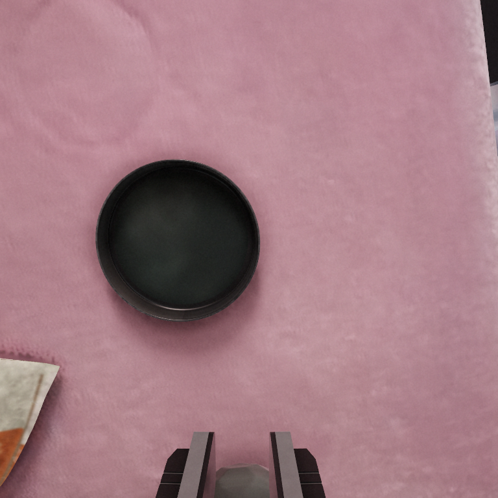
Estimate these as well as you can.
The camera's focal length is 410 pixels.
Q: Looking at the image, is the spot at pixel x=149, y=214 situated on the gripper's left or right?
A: left
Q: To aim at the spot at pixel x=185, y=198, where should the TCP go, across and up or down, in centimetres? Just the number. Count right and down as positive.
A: [-3.1, -8.0]
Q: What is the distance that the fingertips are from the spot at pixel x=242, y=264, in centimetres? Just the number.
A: 10.7
